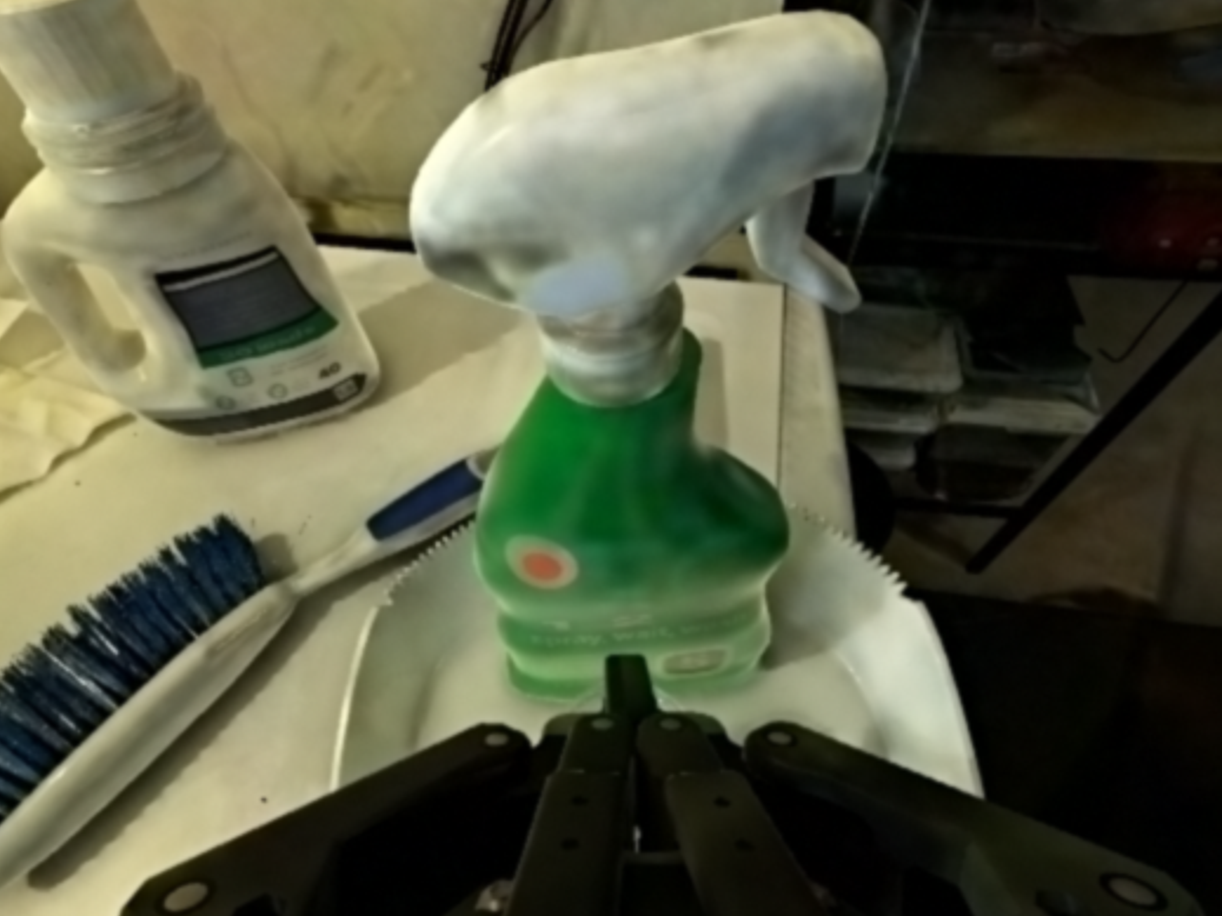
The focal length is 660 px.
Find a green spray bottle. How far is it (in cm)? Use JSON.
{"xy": [568, 493], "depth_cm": 17.7}
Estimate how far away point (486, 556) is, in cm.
21.2
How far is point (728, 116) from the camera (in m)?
0.103
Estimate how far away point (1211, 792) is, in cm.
118.4
